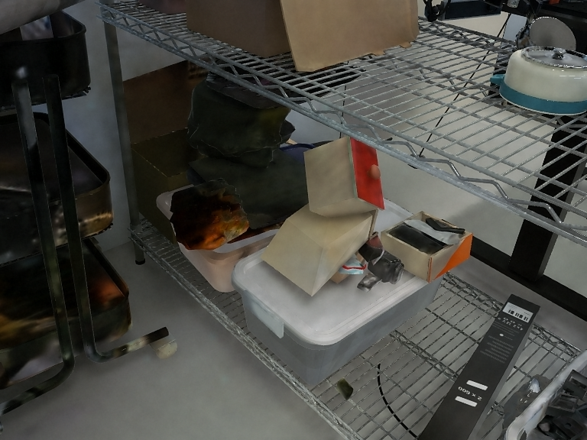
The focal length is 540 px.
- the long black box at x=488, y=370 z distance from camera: 97.4cm
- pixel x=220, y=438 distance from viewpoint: 110.7cm
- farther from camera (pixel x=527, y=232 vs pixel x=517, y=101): pixel x=527, y=232
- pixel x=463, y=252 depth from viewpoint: 111.5cm
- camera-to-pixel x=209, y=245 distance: 105.1cm
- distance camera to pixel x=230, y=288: 126.5cm
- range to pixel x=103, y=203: 101.0cm
